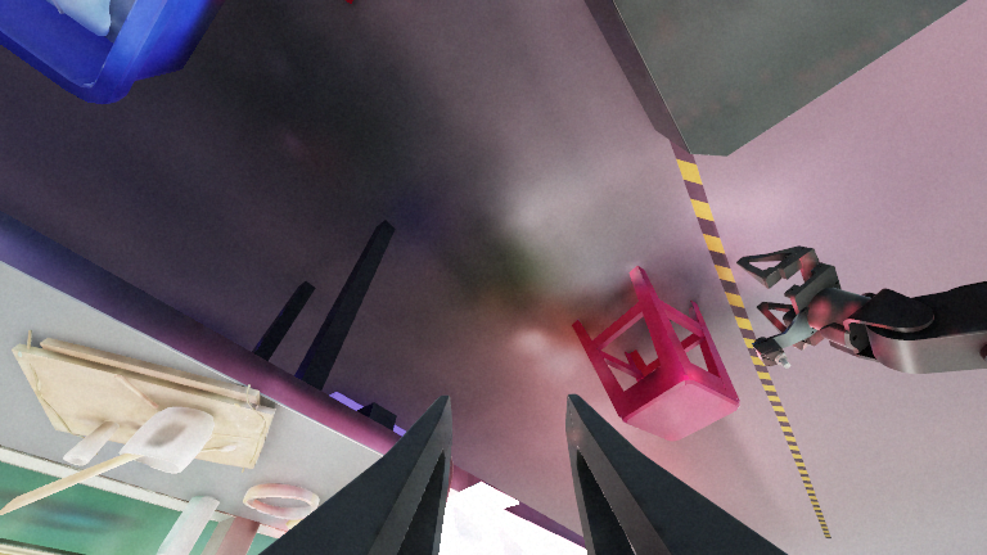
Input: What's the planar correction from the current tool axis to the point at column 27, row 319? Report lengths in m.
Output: 0.339 to the left / 0.042 down
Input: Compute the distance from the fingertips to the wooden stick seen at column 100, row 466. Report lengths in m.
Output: 0.336
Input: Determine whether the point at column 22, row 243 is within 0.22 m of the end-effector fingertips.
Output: No
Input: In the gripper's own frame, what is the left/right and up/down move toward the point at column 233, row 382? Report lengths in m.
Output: 0.228 to the left / 0.114 down
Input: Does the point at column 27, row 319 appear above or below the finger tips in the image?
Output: Above
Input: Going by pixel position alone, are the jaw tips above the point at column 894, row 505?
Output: Yes
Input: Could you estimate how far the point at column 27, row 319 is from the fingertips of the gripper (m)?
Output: 0.364
